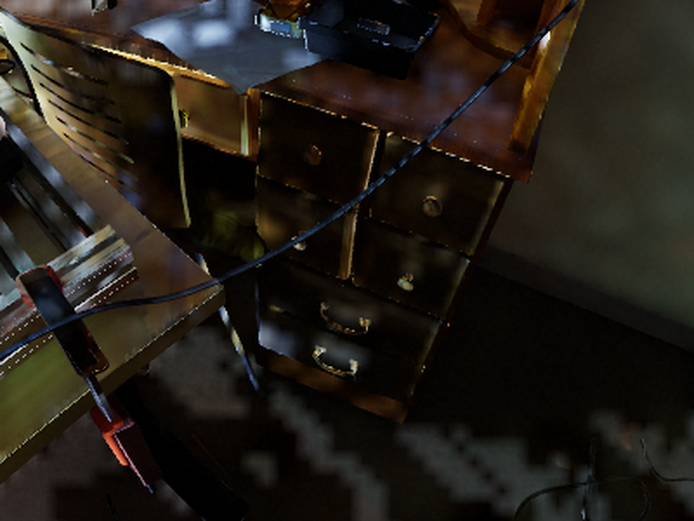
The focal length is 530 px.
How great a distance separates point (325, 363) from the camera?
1.109 meters

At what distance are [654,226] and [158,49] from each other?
1.217 meters

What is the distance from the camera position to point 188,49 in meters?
0.692

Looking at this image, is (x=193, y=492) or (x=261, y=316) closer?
(x=193, y=492)

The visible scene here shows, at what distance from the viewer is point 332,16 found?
2.522 feet

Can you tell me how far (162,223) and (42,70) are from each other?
1.116ft

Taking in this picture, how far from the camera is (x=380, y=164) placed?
706mm

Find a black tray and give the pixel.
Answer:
(320, 30)

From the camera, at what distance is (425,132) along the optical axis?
0.633 metres

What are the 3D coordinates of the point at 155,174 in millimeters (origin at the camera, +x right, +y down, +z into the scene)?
(-300, -134, 792)

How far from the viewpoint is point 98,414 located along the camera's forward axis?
1.277 ft

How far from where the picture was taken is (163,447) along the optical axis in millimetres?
974

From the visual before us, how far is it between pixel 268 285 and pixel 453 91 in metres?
0.495

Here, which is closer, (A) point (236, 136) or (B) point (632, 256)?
(A) point (236, 136)

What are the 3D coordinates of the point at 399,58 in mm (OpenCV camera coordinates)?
(65, -265, 662)

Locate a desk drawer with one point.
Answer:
(396,268)

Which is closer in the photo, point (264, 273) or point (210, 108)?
point (210, 108)

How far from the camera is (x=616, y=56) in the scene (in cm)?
99.5

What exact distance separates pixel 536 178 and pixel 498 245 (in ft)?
0.872
